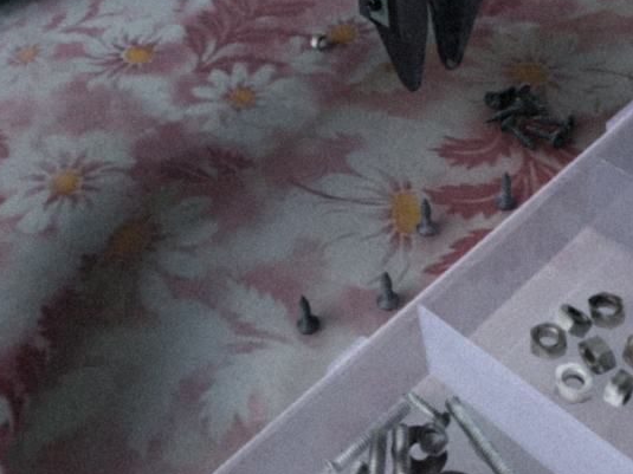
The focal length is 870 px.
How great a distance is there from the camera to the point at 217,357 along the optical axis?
296 mm

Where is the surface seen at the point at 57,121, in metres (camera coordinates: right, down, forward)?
(-0.120, -0.053, 0.391)

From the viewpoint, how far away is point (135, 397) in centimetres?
28.9

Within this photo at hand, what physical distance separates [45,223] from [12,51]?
135 millimetres

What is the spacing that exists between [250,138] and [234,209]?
0.134 feet

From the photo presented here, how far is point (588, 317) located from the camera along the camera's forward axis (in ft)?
0.937

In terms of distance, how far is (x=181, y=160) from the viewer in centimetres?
36.3

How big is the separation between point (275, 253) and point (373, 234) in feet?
0.121

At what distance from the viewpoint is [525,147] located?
34.3 cm

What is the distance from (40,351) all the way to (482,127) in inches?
7.50

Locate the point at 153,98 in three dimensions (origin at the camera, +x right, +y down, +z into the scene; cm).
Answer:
(-7.6, -6.4, 39.3)

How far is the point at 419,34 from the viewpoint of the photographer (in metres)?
0.279

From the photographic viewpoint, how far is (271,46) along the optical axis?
408 millimetres

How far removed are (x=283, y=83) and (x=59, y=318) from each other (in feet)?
0.480

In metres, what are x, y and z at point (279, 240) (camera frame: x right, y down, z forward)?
(-0.014, 0.001, 0.326)

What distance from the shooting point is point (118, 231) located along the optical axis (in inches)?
13.37

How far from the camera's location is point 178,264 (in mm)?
325
